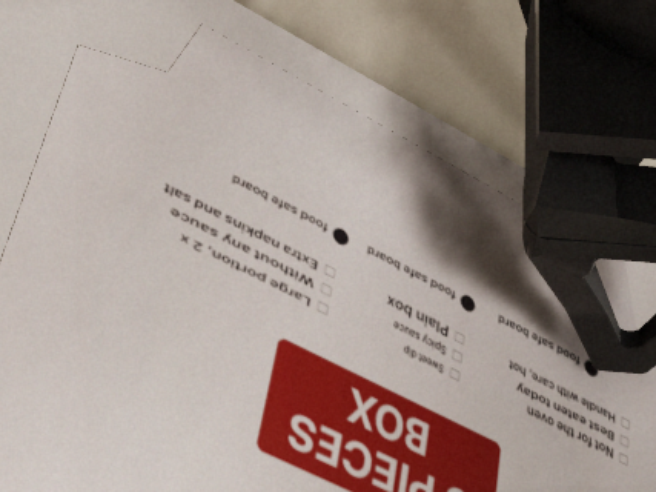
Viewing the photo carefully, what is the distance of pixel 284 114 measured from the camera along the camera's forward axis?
1.327ft

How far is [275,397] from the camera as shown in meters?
0.363

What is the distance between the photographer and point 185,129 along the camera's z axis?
0.383 m

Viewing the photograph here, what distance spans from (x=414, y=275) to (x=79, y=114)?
9.7 cm

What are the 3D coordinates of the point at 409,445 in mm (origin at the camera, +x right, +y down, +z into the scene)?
(20, 48, 379)

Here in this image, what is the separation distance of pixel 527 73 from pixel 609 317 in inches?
2.57

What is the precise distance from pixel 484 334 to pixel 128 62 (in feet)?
0.382

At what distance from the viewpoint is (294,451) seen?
359 mm

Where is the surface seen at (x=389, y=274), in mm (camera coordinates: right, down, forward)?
(16, 7, 400)

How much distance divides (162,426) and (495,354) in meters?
0.105

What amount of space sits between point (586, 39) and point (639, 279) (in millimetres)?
122

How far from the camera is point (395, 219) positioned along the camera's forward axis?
1.346 feet

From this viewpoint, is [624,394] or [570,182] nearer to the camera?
[570,182]

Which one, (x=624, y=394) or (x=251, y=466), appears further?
(x=624, y=394)

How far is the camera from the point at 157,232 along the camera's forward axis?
0.365 m

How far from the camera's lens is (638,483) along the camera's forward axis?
417 mm

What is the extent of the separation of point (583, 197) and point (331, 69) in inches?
4.03

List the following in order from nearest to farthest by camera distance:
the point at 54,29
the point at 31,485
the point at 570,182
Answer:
the point at 31,485 → the point at 570,182 → the point at 54,29

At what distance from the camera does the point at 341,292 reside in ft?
1.274

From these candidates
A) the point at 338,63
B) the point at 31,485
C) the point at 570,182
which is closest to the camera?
the point at 31,485

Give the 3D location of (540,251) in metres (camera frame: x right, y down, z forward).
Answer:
(0.048, 0.001, 0.352)

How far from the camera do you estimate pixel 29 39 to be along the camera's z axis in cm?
36.9

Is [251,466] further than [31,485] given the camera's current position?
Yes
